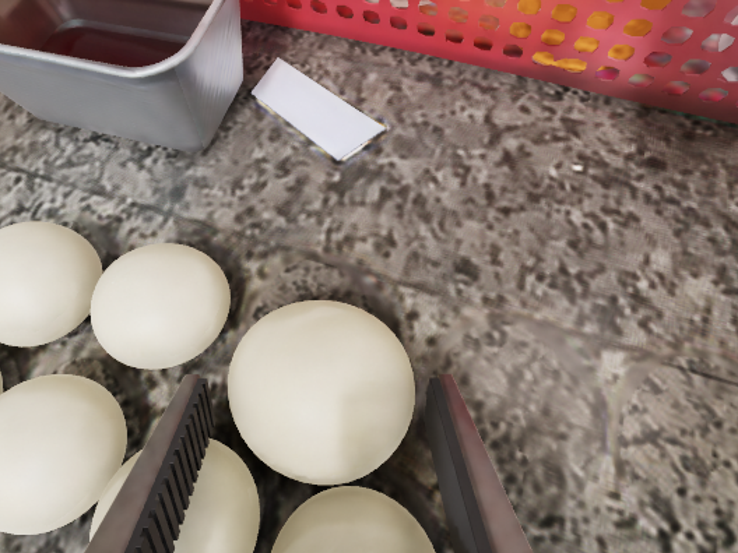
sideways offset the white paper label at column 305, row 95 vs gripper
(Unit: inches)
0.5 in to the left.
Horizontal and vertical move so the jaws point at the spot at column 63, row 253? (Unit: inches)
4.1 in to the left / 1.2 in up.
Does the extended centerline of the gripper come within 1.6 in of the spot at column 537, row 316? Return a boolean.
False
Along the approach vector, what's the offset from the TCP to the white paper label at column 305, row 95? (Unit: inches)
About 5.2 in.
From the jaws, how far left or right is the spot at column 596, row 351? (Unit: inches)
4.3 in to the right.
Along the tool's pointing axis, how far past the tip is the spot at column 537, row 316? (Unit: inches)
About 1.1 in.
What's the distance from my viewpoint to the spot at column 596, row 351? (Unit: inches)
About 6.6 in.
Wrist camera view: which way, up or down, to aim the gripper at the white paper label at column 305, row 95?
Up.
